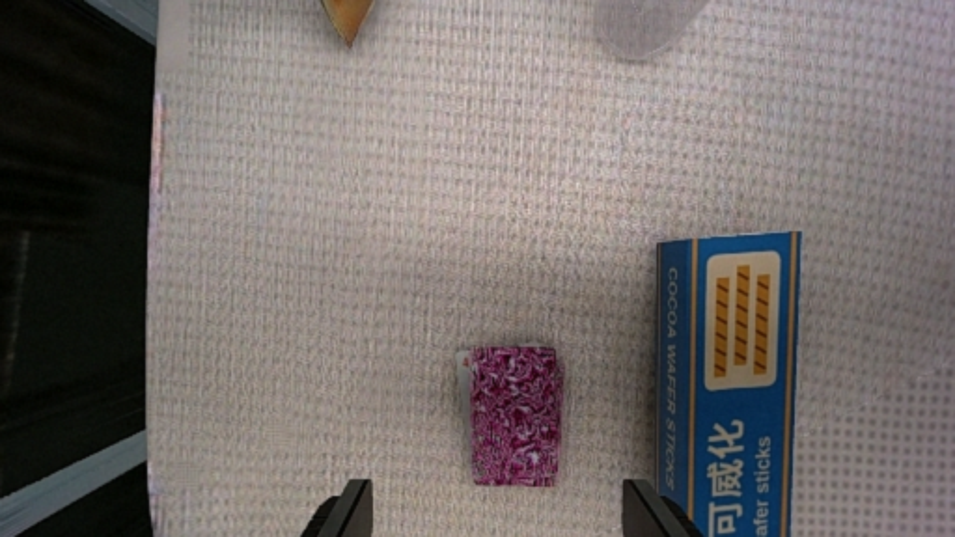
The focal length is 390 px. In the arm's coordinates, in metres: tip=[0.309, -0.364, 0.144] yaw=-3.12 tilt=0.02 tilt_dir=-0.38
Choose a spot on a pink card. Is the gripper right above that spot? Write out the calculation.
Pink card: pixel (497, 416)
Where the gripper would land: (491, 385)
Error right in the picture ≈ 0.004 m
Error up in the picture ≈ -0.021 m
Picture right, in the arm's axes = (cos(yaw), sin(yaw)) = (cos(-3.12), sin(-3.12)) = (-1.000, -0.022)
Picture up, in the arm's axes = (-sin(yaw), cos(yaw)) = (0.022, -1.000)
Move = error right * picture right + error up * picture up = 0.004 * (-1.000, -0.022) + (-0.021) * (0.022, -1.000) = (-0.004, 0.021) m
Target = tip + move = (0.309, -0.364) + (-0.004, 0.021) = (0.305, -0.343) m
Length of the move = sqrt((-0.004)^2 + 0.021^2) = 0.021 m
Lined up (within 0.02 m)? 0.021 >= 0.02, so no
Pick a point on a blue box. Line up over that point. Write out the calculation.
Blue box: pixel (741, 386)
Where the gripper would land: (491, 385)
Error right in the picture ≈ 0.142 m
Error up in the picture ≈ 0.010 m
Picture right, in the arm's axes = (cos(yaw), sin(yaw)) = (cos(-3.12), sin(-3.12)) = (-1.000, -0.022)
Picture up, in the arm's axes = (-sin(yaw), cos(yaw)) = (0.022, -1.000)
Move = error right * picture right + error up * picture up = 0.142 * (-1.000, -0.022) + 0.010 * (0.022, -1.000) = (-0.142, -0.013) m
Target = tip + move = (0.309, -0.364) + (-0.142, -0.013) = (0.167, -0.377) m
Length of the move = sqrt((-0.142)^2 + (-0.013)^2) = 0.143 m
Lined up to begin with (within 0.02 m)? 0.143 >= 0.02, so no
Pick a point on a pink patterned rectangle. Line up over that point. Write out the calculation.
Pink patterned rectangle: pixel (543, 483)
Where the gripper would land: (491, 385)
Error right in the picture ≈ 0.036 m
Error up in the picture ≈ -0.069 m
Picture right, in the arm's axes = (cos(yaw), sin(yaw)) = (cos(-3.12), sin(-3.12)) = (-1.000, -0.022)
Picture up, in the arm's axes = (-sin(yaw), cos(yaw)) = (0.022, -1.000)
Move = error right * picture right + error up * picture up = 0.036 * (-1.000, -0.022) + (-0.069) * (0.022, -1.000) = (-0.038, 0.068) m
Target = tip + move = (0.309, -0.364) + (-0.038, 0.068) = (0.271, -0.296) m
Length of the move = sqrt((-0.038)^2 + 0.068^2) = 0.078 m
Lined up to begin with (within 0.02 m)? 0.078 >= 0.02, so no
